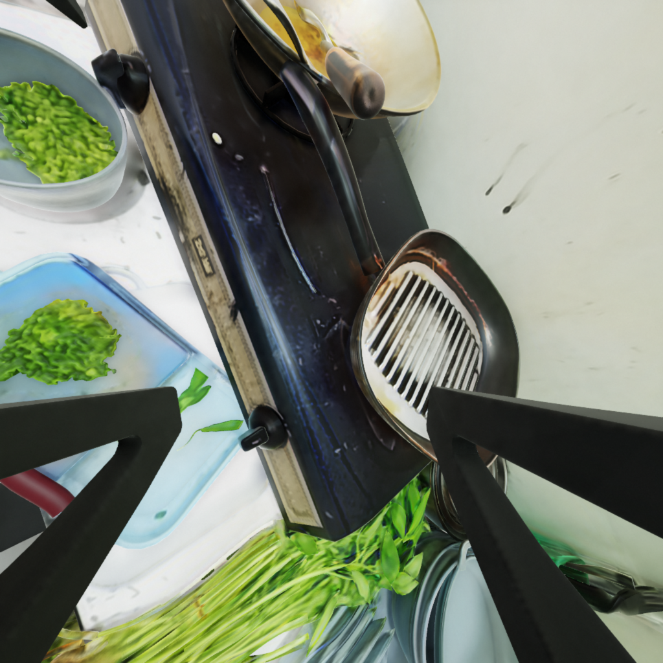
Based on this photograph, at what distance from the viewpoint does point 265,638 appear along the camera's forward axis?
10.50 inches

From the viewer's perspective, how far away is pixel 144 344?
0.889 ft

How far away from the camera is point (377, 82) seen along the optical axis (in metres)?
0.13

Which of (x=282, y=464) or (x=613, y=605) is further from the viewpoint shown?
(x=613, y=605)

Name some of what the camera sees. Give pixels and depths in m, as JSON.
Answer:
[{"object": "black grill pan", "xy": [468, 340], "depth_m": 0.366}, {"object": "gray bowl", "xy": [17, 56], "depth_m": 0.242}, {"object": "wooden handled utensil", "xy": [350, 84], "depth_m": 0.139}]

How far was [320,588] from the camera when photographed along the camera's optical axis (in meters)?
0.29

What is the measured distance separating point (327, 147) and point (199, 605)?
47.8 cm

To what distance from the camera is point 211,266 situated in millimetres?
269

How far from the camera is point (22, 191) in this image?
0.732 ft

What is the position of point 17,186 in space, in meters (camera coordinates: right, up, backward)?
(-0.283, 0.130, -0.215)

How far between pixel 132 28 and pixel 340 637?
0.72m

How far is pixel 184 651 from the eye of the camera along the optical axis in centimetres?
23.3

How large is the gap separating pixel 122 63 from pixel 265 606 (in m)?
0.61

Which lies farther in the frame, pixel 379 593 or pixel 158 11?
pixel 379 593

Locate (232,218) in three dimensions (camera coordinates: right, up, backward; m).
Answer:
(-0.106, 0.121, -0.255)

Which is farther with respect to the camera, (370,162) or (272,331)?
(370,162)

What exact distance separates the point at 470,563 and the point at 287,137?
24.41 inches

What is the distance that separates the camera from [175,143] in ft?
0.84
